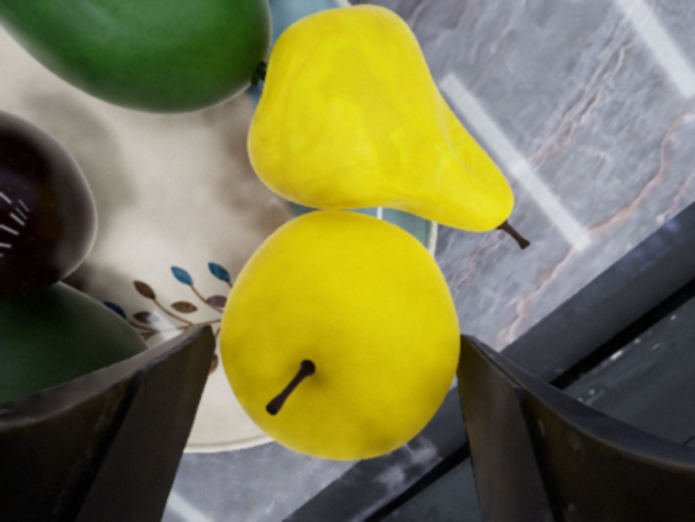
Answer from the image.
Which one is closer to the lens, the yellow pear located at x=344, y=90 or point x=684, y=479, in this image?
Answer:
point x=684, y=479
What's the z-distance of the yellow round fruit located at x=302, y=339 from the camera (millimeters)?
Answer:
113 mm
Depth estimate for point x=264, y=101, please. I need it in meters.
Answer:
0.121 m
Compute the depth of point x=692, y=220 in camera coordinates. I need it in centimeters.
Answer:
18.9 cm
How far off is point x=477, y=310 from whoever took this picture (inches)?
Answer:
7.6 in
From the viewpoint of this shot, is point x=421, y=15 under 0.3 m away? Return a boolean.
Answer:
true
